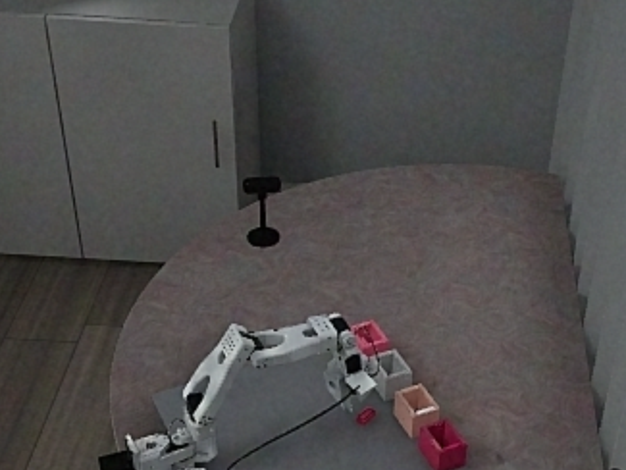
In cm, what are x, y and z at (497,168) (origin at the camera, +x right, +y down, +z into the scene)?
(40.3, -14.5, 240.6)

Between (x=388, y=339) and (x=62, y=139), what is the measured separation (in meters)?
1.55

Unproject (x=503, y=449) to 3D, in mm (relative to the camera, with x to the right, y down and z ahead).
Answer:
(299, 337, 1713)

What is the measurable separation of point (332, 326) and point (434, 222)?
0.67 metres

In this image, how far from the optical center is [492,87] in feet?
11.03

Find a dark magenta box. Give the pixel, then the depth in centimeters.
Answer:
(442,432), 170.1 centimeters

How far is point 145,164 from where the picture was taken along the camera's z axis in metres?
3.12

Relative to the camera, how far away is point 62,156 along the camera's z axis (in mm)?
3137

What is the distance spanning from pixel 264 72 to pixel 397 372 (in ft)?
5.92

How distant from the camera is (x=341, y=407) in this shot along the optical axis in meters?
1.79

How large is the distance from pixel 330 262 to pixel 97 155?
3.961 feet

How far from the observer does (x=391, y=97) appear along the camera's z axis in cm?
341.7

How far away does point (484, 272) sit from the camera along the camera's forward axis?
2.10 meters

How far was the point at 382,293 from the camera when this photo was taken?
2.04 meters

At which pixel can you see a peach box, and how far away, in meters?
(418,397), 1.767 meters

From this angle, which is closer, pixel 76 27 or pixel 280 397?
pixel 280 397

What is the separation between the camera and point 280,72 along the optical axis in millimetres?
3410
